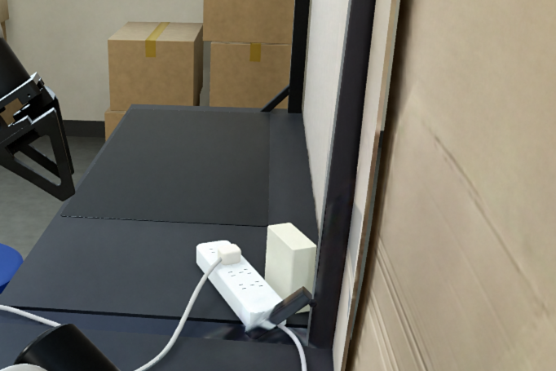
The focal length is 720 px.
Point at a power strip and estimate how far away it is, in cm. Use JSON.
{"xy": [249, 300], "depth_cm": 105.0}
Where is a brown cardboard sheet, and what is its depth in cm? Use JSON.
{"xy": [380, 53], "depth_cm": 74.0}
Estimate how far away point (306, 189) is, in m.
1.55
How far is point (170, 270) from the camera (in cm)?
121.3
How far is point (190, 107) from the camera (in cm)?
215.6
